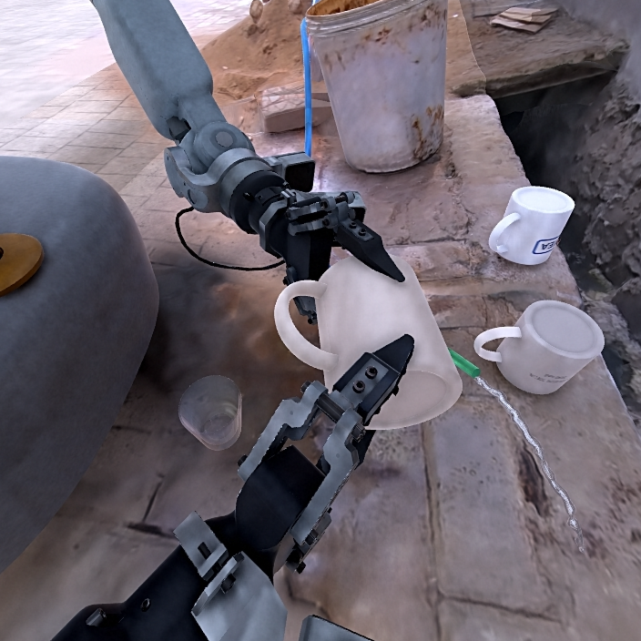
Query: Edge to edge, how wide is the white mug at (523, 357)?
Result: 121 mm.
Query: Check whether the width of the clear drinking glass at (221, 396) is under 200 mm.
Result: Yes.
Query: Please give distance of the white stained bucket at (383, 118) from the block at (289, 117).
Result: 417 mm.
Query: need distance the white mug at (523, 357) to the clear drinking glass at (221, 396)
Result: 386 mm.
